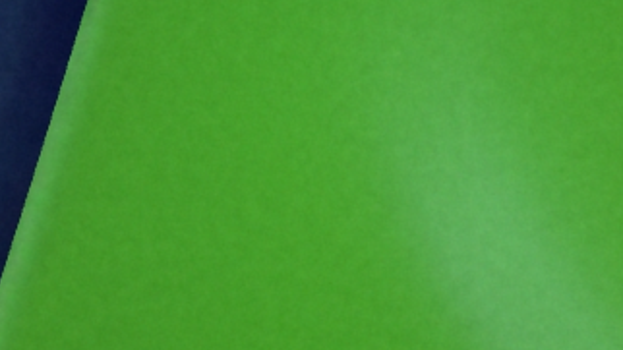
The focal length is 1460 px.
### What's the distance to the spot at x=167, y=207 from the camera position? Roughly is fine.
23 cm

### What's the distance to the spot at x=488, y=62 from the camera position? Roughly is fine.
24 cm

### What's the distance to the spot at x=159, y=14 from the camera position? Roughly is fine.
24 cm

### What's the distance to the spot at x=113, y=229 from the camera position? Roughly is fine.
23 cm

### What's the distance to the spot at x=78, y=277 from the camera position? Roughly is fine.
23 cm

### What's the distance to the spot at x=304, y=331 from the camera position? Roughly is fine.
22 cm

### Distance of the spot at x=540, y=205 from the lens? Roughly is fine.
23 cm

